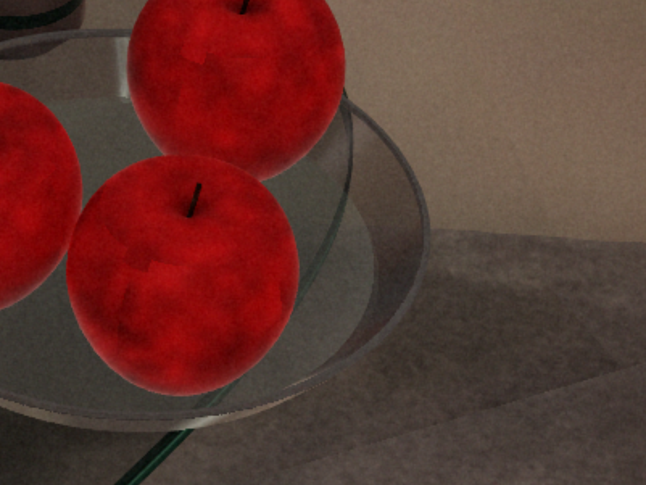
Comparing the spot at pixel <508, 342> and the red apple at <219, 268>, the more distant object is the spot at pixel <508, 342>.
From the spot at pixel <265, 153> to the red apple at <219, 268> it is 0.1 metres.
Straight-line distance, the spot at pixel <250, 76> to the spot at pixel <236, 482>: 0.5 metres.
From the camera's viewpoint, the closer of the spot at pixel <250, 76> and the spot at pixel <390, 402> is the spot at pixel <250, 76>.
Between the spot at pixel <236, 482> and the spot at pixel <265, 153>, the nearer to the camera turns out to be the spot at pixel <265, 153>.
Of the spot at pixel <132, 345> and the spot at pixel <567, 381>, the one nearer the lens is the spot at pixel <132, 345>.
